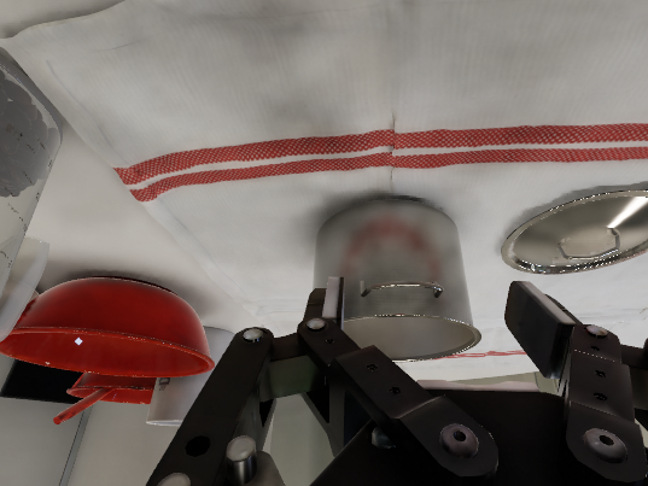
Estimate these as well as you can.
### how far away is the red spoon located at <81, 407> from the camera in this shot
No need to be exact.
42cm

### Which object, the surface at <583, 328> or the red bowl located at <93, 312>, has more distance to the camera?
The red bowl located at <93, 312>

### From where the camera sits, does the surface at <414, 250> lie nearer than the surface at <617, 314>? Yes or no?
Yes

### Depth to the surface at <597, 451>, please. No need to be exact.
6cm

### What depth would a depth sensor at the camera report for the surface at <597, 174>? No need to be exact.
17cm

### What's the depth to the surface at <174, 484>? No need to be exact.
7cm

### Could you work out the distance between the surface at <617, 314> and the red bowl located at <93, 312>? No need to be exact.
44cm

